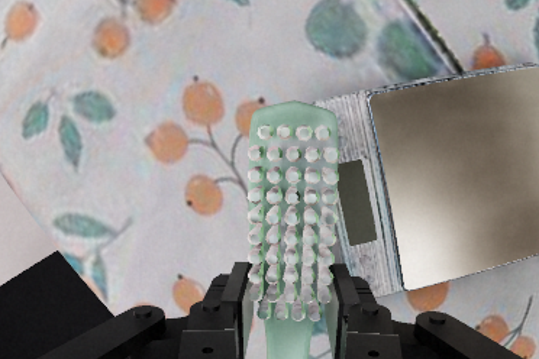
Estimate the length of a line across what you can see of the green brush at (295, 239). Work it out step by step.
Actual size ~ 2.8 cm
Opposite edges: (247, 239), (336, 239)
Size in pixels = 336 - 247 = 89 px
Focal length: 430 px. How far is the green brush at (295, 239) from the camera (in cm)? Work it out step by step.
Distance = focal length * actual size / size in pixels = 430 * 2.8 / 89 = 13.5 cm
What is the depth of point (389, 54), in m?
0.20
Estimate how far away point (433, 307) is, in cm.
22.8
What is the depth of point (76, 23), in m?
0.20
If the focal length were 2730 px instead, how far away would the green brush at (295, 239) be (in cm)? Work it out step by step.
Distance = focal length * actual size / size in pixels = 2730 * 2.8 / 89 = 85.9 cm
